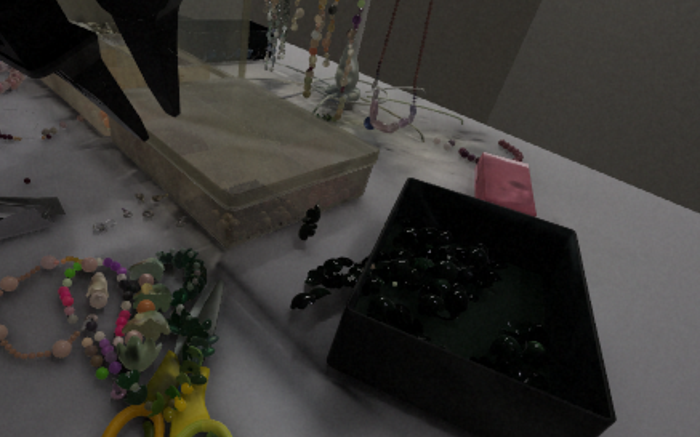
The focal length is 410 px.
**Between the nail clipper located at (13, 213) and the jewellery stand located at (348, 63), what's the distance (m)? Just the number.**
0.310

**What's the distance to the jewellery stand located at (348, 63) from the camera position (m)? Just the number.**
0.413

**The point at (250, 295) and the point at (23, 96): which one is nearer to the camera?**
point at (250, 295)

**From where this photo was taken, how far away is the nail clipper located at (13, 213) (m)? Just the number.**
0.214

**The point at (503, 172) is how far from the camera (m)? Just the number.**
0.384

**Report the depth value at the point at (29, 188). Use m. Just the number.**
0.244

**Is it the case that the point at (635, 399) is closer to the camera than the point at (375, 186)?**
yes

**Tell me the distance from the viewpoint to the point at (625, 223). Use m. Just the number.**
0.395

